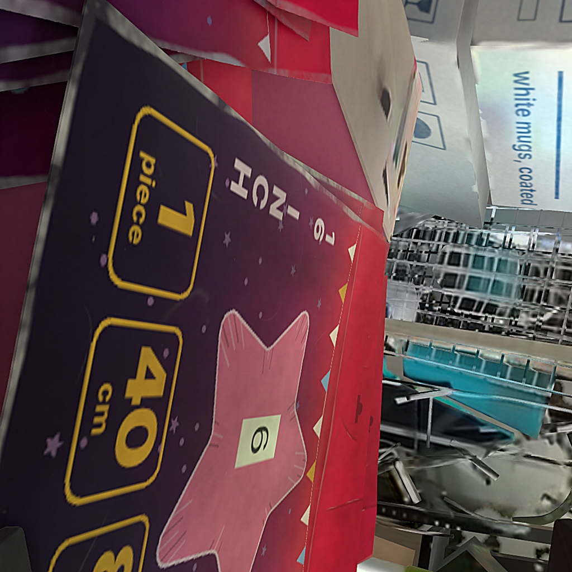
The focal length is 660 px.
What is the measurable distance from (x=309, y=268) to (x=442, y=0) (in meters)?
0.521

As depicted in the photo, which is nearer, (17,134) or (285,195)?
(17,134)

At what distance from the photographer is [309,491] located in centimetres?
27.5

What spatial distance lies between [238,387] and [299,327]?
0.155 feet

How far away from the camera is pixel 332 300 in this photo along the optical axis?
272 mm

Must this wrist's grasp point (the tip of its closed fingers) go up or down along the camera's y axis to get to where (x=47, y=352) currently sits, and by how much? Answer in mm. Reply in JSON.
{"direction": "up", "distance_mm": 33}

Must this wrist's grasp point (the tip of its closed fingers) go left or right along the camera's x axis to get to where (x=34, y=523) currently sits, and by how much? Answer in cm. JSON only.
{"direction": "left", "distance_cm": 4.9}

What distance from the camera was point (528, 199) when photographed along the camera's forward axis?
33.68 inches

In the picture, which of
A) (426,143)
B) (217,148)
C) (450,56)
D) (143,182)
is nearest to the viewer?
(143,182)

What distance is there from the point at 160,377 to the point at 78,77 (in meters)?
0.072

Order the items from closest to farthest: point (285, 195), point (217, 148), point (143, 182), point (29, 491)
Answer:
point (29, 491)
point (143, 182)
point (217, 148)
point (285, 195)

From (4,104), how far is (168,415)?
81 mm

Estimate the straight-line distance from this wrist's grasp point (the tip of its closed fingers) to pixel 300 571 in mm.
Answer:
183

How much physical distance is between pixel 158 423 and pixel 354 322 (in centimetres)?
15.9

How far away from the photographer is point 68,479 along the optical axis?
0.133 m

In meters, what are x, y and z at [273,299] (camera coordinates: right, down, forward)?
(-0.004, 0.004, 0.216)

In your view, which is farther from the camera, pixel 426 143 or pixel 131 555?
pixel 426 143

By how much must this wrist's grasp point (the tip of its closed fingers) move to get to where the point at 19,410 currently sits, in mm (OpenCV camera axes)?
(-49, -23, 7)

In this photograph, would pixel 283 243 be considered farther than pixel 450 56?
No

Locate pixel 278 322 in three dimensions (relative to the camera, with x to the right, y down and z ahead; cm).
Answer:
(-0.3, 1.2, 22.2)

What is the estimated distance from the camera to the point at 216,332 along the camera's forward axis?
0.183 metres

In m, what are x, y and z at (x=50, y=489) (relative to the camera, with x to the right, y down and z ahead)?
(-0.046, 0.040, 0.128)

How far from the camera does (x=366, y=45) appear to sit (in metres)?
0.352

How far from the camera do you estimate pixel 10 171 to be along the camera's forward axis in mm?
141

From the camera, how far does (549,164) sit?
2.530 feet

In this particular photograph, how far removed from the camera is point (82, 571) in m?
0.141
